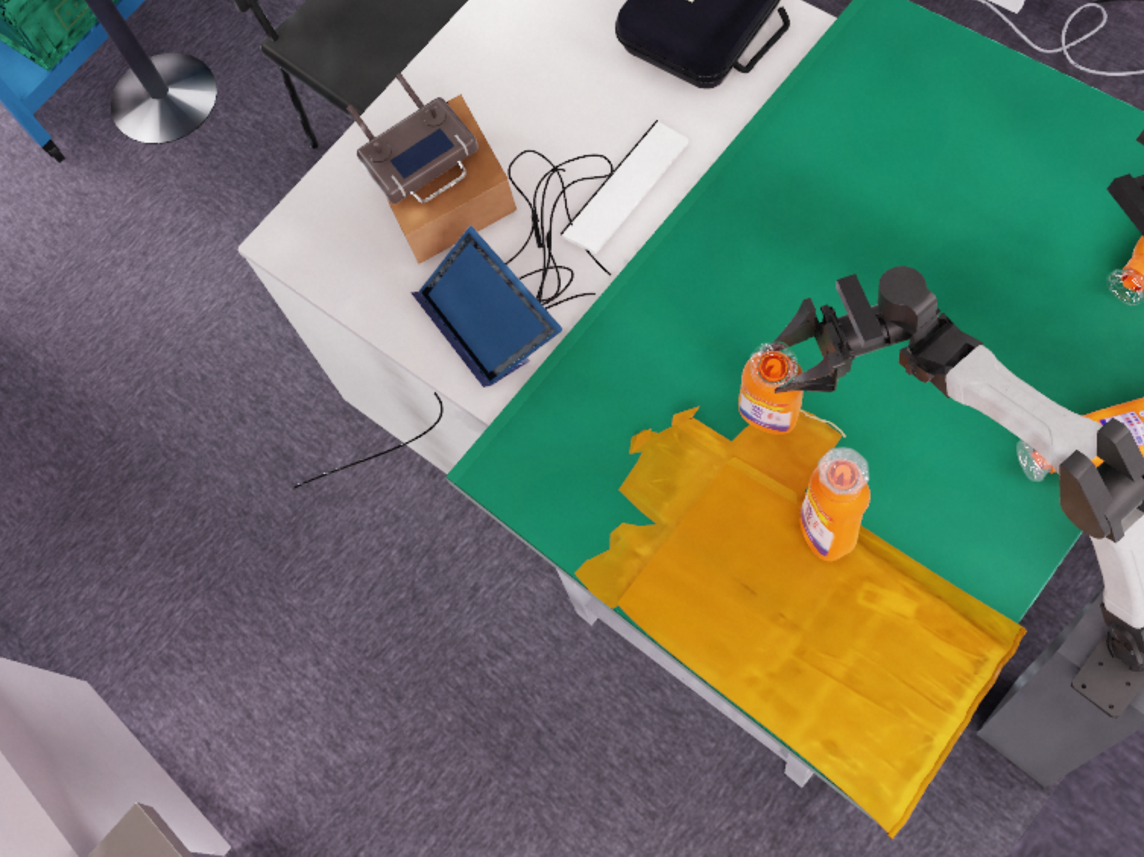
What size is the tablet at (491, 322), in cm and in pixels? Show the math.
True span ≈ 22.8 cm
Endpoints: (440, 264), (527, 363)
Span in pixels = √((527 − 440)² + (363 − 264)²) = 132 px
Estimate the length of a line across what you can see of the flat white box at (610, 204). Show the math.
True span ≈ 27.9 cm
Endpoints: (577, 244), (673, 130)
Span in pixels = √((673 − 577)² + (244 − 130)²) = 149 px
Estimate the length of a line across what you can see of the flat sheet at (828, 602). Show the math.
True span ≈ 61.6 cm
Endpoints: (630, 441), (970, 719)
Span in pixels = √((970 − 630)² + (719 − 441)²) = 439 px
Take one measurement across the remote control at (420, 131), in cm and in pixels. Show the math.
True span ≈ 18.6 cm
Endpoints: (364, 169), (452, 111)
Span in pixels = √((452 − 364)² + (169 − 111)²) = 105 px
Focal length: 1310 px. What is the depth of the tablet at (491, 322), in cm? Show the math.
Distance = focal length × true span ÷ span in pixels = 1310 × 22.8 ÷ 132 = 226.3 cm
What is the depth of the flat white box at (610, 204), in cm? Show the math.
Distance = focal length × true span ÷ span in pixels = 1310 × 27.9 ÷ 149 = 245.3 cm
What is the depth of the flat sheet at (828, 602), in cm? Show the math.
Distance = focal length × true span ÷ span in pixels = 1310 × 61.6 ÷ 439 = 183.8 cm
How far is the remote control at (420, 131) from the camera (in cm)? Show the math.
Distance = focal length × true span ÷ span in pixels = 1310 × 18.6 ÷ 105 = 232.1 cm
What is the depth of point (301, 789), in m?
2.665
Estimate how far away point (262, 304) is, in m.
3.221
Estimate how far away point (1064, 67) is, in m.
3.072
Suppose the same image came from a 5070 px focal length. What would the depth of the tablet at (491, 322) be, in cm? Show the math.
Distance = focal length × true span ÷ span in pixels = 5070 × 22.8 ÷ 132 = 875.7 cm
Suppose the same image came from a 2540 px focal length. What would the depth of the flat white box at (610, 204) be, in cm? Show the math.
Distance = focal length × true span ÷ span in pixels = 2540 × 27.9 ÷ 149 = 475.6 cm
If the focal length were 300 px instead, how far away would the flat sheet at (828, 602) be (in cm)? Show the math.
Distance = focal length × true span ÷ span in pixels = 300 × 61.6 ÷ 439 = 42.1 cm
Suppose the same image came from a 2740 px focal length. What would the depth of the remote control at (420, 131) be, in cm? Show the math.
Distance = focal length × true span ÷ span in pixels = 2740 × 18.6 ÷ 105 = 485.4 cm
